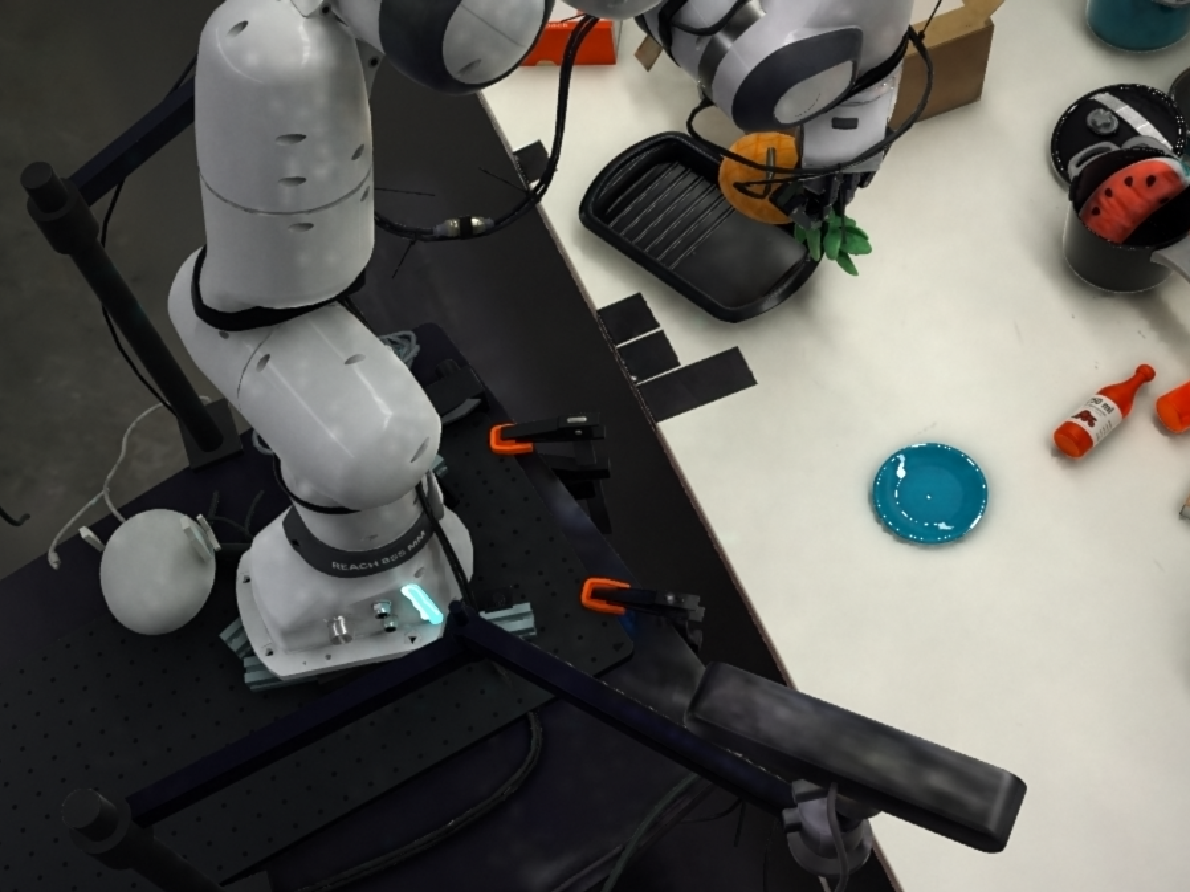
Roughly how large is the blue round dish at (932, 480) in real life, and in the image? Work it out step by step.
Physical size ≈ 9.9 cm
Edge pixels: (873, 484), (986, 502)
Apparent size = √((986 - 873)² + (502 - 484)²) = 114 px
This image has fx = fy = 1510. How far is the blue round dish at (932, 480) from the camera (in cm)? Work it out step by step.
Depth = focal length · physical size / apparent size = 1510 · 9.9 / 114 = 131.1 cm
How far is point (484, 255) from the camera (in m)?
2.577
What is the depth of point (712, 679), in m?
0.813
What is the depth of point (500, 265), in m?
2.560
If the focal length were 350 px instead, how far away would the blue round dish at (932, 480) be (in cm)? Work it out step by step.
Depth = focal length · physical size / apparent size = 350 · 9.9 / 114 = 30.4 cm
